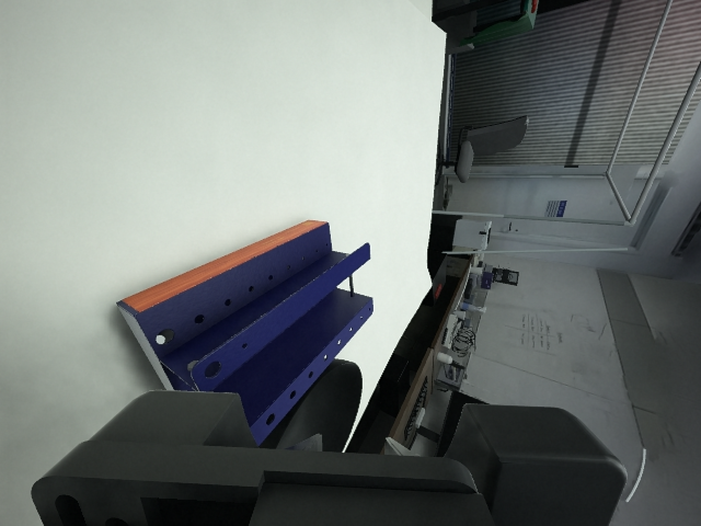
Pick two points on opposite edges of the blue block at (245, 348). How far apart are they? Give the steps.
Real size ≈ 19.6 cm
Opposite edges: (163, 384), (369, 295)
Size in pixels = √((369 - 163)² + (384 - 295)²) = 224 px
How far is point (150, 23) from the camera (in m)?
0.154
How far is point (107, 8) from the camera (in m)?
0.138
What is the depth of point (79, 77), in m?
0.134
